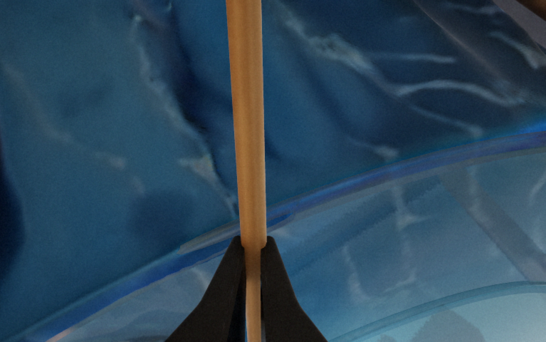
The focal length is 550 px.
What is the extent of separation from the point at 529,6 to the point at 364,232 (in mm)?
889

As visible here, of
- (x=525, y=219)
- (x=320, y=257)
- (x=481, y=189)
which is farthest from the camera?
(x=525, y=219)

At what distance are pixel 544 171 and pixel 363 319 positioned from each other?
8.67 inches

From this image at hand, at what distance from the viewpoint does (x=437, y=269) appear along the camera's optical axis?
0.544m

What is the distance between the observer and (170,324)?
1.308ft

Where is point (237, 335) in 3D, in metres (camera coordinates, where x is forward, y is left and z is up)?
(0.112, 0.007, -0.033)

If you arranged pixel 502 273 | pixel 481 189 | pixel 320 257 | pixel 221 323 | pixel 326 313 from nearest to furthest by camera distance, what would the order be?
pixel 221 323 < pixel 320 257 < pixel 481 189 < pixel 326 313 < pixel 502 273

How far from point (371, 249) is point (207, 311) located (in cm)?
36.4

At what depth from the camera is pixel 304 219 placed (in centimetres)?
38.0

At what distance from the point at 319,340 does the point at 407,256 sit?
41.6 centimetres

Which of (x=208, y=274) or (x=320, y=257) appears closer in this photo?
(x=208, y=274)

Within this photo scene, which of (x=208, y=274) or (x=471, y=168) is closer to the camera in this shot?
(x=208, y=274)

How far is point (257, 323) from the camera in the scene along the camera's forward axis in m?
0.151

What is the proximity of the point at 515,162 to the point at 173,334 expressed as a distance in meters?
0.424

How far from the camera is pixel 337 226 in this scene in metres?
0.405

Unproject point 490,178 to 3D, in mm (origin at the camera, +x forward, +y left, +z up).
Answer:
(458, -181, -6)

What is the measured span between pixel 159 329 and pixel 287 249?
4.27 inches

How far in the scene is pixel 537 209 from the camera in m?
0.547

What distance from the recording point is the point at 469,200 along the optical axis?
0.469m

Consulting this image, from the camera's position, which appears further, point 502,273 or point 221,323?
point 502,273

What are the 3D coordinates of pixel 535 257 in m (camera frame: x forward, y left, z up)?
(0.647, -0.308, -0.101)

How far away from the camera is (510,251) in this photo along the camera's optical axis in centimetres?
59.7

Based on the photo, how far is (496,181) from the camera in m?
0.466
